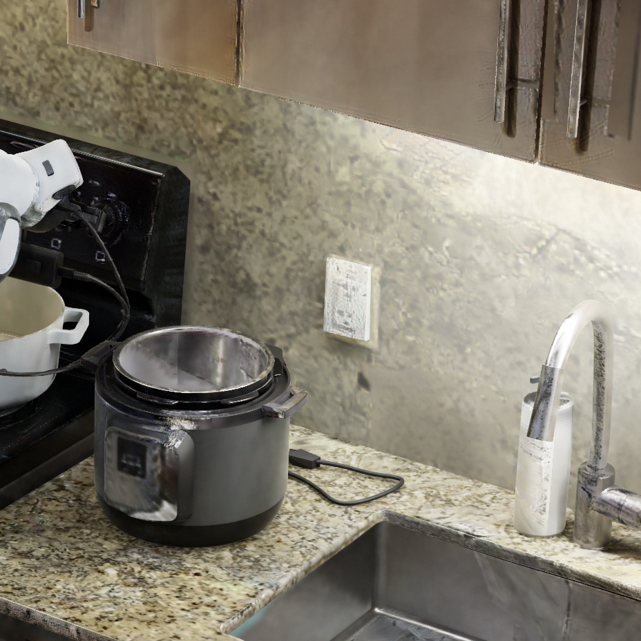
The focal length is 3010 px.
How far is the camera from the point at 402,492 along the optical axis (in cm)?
389.7

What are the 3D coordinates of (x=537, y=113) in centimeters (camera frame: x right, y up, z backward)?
(24.1, 23.0, -334.5)

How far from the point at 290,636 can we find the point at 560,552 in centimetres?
35.3

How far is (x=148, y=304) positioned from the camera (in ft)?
13.169

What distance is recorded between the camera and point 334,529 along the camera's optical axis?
3.797 metres

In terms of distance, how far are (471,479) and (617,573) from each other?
11.77 inches

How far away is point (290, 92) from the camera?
3521mm

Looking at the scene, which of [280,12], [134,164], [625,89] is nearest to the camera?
[625,89]

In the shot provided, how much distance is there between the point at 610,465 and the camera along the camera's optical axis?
376.7 cm

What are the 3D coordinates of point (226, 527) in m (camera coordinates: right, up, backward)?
(-0.116, -0.256, -3.719)

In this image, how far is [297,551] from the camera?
3740mm

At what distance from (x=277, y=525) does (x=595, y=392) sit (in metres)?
0.439

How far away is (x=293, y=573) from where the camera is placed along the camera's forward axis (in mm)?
3691

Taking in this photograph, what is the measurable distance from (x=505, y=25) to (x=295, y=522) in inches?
31.83

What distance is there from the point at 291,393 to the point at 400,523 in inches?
9.90

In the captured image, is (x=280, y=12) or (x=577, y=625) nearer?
(x=280, y=12)

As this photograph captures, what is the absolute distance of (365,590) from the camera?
3.877 meters

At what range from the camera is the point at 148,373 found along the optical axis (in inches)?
150.94

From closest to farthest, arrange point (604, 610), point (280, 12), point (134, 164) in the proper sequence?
point (280, 12)
point (604, 610)
point (134, 164)

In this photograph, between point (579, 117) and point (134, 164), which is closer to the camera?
point (579, 117)

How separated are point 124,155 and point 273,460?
517mm

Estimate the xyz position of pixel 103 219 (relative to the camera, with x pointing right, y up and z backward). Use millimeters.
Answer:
(-281, 130, -3888)

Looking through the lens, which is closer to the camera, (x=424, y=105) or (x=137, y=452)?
(x=424, y=105)
